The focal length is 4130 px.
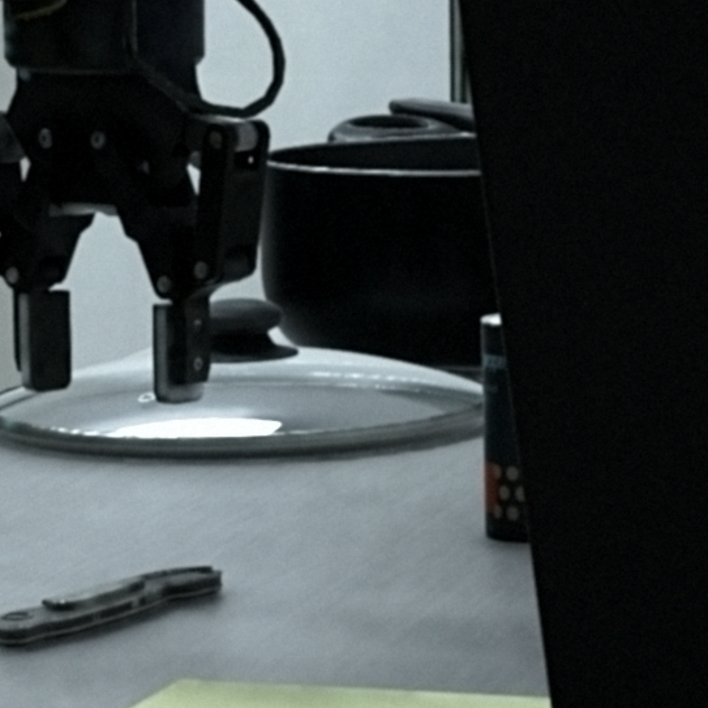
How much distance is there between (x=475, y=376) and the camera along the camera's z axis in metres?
2.11

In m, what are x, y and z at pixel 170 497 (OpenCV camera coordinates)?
(-0.079, 0.061, 1.762)

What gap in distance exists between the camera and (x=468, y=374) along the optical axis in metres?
2.12

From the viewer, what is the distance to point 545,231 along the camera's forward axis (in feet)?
2.14

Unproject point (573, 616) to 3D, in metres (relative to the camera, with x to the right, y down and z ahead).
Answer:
(0.035, 0.042, 0.659)

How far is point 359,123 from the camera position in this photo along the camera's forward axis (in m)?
2.37

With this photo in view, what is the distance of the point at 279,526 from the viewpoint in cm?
168.6

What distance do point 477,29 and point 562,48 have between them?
1.4 cm

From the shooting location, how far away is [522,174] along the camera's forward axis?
65.1cm

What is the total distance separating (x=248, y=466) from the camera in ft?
6.04

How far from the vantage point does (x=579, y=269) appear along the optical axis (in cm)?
65.1

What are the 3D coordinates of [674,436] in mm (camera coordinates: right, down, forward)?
(50, 13, 651)

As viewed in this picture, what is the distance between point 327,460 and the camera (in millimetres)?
1850
